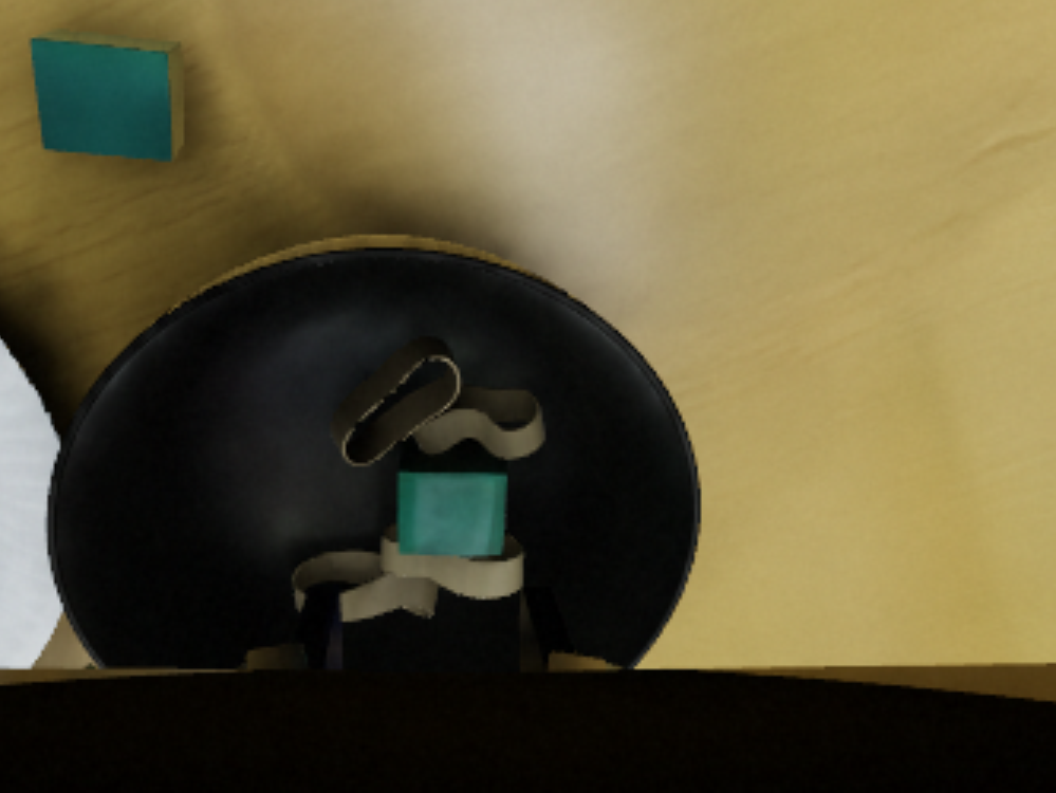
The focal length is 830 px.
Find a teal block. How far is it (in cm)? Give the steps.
Location: (464, 521)
Edge pixels: (396, 498), (507, 498)
Size in pixels = 507 - 396 = 111 px
True size ≈ 3.5 cm
Depth = focal length · true size / size in pixels = 830 · 3.5 / 111 = 26.2 cm
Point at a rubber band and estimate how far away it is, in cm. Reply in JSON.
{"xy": [451, 426], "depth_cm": 26.0}
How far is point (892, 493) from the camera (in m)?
0.311
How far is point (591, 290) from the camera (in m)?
0.264
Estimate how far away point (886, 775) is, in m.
0.017
